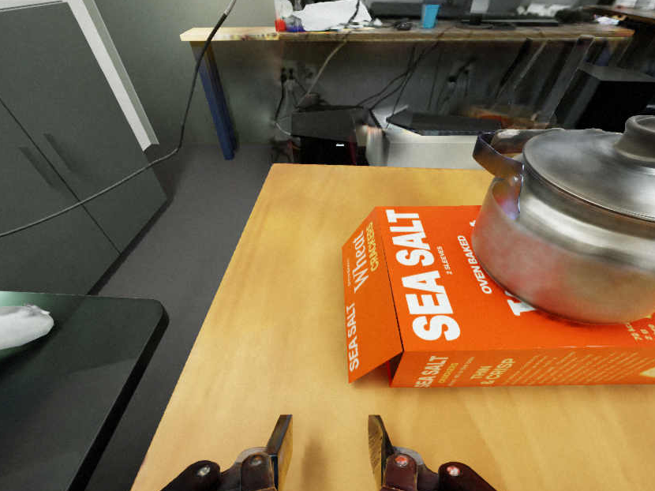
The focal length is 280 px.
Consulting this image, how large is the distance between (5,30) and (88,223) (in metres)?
0.628

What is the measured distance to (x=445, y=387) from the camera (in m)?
0.197

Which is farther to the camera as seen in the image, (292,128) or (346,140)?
(292,128)

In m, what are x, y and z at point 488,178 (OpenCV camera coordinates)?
(0.222, -0.093, 0.393)

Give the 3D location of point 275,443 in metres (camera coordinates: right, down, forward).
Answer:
(-0.024, 0.090, 0.127)

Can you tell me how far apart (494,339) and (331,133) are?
1455mm

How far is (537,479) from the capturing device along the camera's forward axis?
159 millimetres

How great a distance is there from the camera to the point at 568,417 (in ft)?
0.597

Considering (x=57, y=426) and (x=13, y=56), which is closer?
(x=57, y=426)

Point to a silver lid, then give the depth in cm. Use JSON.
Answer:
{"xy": [598, 163], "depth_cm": 13.9}

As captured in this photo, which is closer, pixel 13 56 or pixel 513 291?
pixel 513 291

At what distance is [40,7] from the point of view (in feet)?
3.243

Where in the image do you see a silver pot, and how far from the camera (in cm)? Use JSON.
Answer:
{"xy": [554, 243], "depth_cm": 14.2}

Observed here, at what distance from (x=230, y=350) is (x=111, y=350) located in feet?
0.311

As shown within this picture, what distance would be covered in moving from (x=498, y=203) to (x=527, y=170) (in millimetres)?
22

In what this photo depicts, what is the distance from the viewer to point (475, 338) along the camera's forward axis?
0.161m

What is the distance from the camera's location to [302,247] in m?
0.302

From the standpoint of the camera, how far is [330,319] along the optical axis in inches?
9.41

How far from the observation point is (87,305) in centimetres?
25.7
